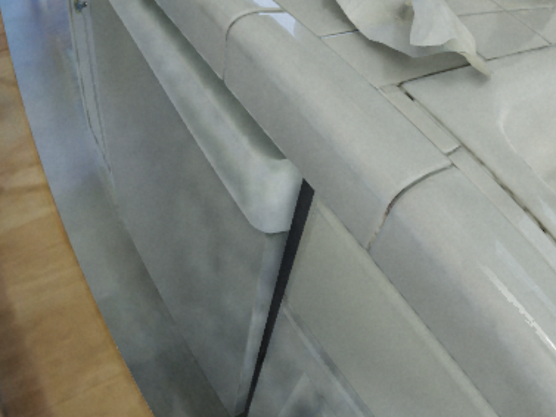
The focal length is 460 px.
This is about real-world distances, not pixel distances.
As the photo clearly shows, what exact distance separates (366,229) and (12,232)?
16.7 cm

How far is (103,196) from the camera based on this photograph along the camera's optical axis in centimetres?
129.3

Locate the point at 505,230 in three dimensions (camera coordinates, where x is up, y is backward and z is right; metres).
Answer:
(-0.010, -0.190, 0.103)

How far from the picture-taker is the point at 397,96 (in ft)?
0.798

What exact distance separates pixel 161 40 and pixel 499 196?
306 millimetres

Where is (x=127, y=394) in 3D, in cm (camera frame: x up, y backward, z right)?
(-6.4, -14.5, -5.3)

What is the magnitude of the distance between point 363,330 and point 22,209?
0.685ft

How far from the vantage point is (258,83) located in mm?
264

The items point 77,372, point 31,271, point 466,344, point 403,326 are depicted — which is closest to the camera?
point 77,372

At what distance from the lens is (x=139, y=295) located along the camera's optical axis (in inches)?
44.14

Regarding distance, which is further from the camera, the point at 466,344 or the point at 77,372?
the point at 466,344

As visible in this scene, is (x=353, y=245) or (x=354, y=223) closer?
(x=354, y=223)

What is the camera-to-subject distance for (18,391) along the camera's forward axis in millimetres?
137

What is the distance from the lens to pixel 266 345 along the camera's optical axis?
0.544 meters

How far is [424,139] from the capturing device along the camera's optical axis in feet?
0.726

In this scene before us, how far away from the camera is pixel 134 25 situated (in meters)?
0.440

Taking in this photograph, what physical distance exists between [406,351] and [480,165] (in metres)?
0.112
